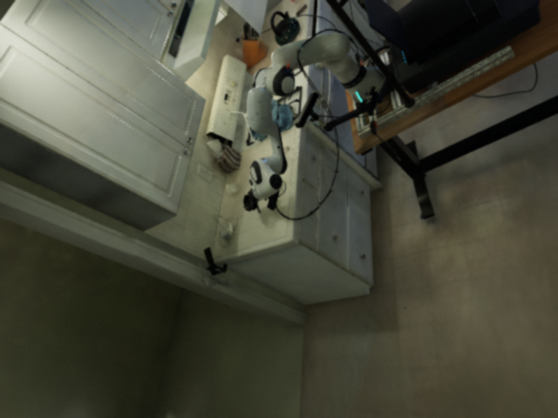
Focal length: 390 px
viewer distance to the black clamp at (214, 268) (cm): 217
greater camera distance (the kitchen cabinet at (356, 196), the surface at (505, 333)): kitchen cabinet at (356, 196)
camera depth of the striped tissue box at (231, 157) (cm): 250
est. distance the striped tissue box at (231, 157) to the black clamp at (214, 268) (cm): 74
